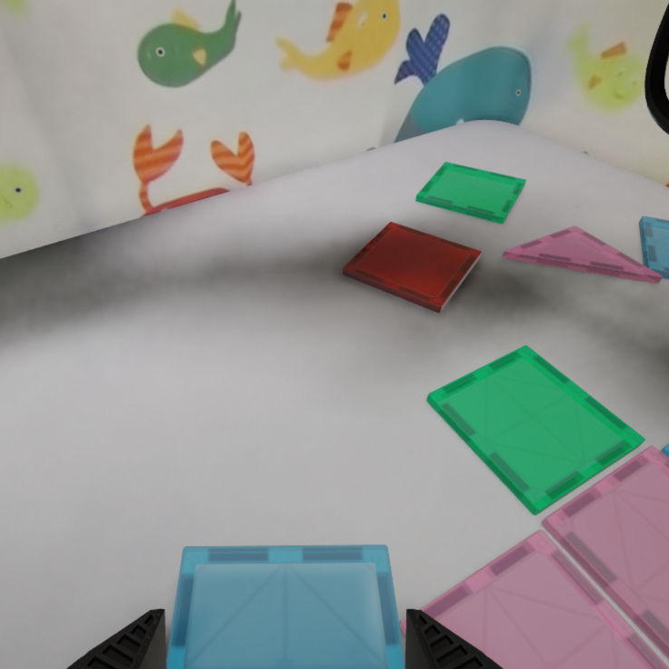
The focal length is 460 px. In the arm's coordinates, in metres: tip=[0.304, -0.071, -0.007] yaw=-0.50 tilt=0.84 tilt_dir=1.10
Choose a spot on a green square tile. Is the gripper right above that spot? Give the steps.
Green square tile: pixel (539, 438)
Spot straight below the gripper: (288, 650)
Gap right in the picture ≈ 0.124 m
Gap up in the picture ≈ 0.087 m
Picture right, in the arm's axes = (cos(yaw), sin(yaw)) = (cos(-0.50), sin(-0.50)) = (0.878, -0.479)
Picture up, in the arm's axes = (-sin(yaw), cos(yaw)) = (0.479, 0.878)
Move = gap right * picture right + gap up * picture up = 0.124 * (0.878, -0.479) + 0.087 * (0.479, 0.878) = (0.151, 0.017) m
Target = tip + move = (0.304, -0.071) + (0.151, 0.017) = (0.455, -0.054) m
Length of the move = sqrt(0.151^2 + 0.017^2) = 0.152 m
Lined up (within 0.02 m)? 0.152 >= 0.02, so no
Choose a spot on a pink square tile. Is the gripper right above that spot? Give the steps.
Pink square tile: pixel (636, 511)
Spot straight below the gripper: (288, 650)
Gap right in the picture ≈ 0.153 m
Gap up in the picture ≈ 0.050 m
Picture right, in the arm's axes = (cos(yaw), sin(yaw)) = (cos(-0.50), sin(-0.50)) = (0.878, -0.479)
Picture up, in the arm's axes = (-sin(yaw), cos(yaw)) = (0.479, 0.878)
Move = gap right * picture right + gap up * picture up = 0.153 * (0.878, -0.479) + 0.050 * (0.479, 0.878) = (0.158, -0.029) m
Target = tip + move = (0.304, -0.071) + (0.158, -0.029) = (0.462, -0.100) m
Length of the move = sqrt(0.158^2 + (-0.029)^2) = 0.161 m
Lined up (within 0.02 m)? 0.161 >= 0.02, so no
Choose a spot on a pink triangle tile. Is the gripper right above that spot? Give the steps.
Pink triangle tile: pixel (556, 244)
Spot straight below the gripper: (288, 650)
Gap right in the picture ≈ 0.198 m
Gap up in the picture ≈ 0.254 m
Picture right, in the arm's axes = (cos(yaw), sin(yaw)) = (cos(-0.50), sin(-0.50)) = (0.878, -0.479)
Picture up, in the arm's axes = (-sin(yaw), cos(yaw)) = (0.479, 0.878)
Move = gap right * picture right + gap up * picture up = 0.198 * (0.878, -0.479) + 0.254 * (0.479, 0.878) = (0.296, 0.128) m
Target = tip + move = (0.304, -0.071) + (0.296, 0.128) = (0.600, 0.057) m
Length of the move = sqrt(0.296^2 + 0.128^2) = 0.322 m
Lined up (within 0.02 m)? 0.322 >= 0.02, so no
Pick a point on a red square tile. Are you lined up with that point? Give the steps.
Red square tile: pixel (402, 264)
Spot straight below the gripper: (288, 650)
Gap right in the picture ≈ 0.080 m
Gap up in the picture ≈ 0.233 m
Picture right, in the arm's axes = (cos(yaw), sin(yaw)) = (cos(-0.50), sin(-0.50)) = (0.878, -0.479)
Picture up, in the arm's axes = (-sin(yaw), cos(yaw)) = (0.479, 0.878)
Move = gap right * picture right + gap up * picture up = 0.080 * (0.878, -0.479) + 0.233 * (0.479, 0.878) = (0.182, 0.166) m
Target = tip + move = (0.304, -0.071) + (0.182, 0.166) = (0.486, 0.095) m
Length of the move = sqrt(0.182^2 + 0.166^2) = 0.246 m
Lined up (within 0.02 m)? 0.246 >= 0.02, so no
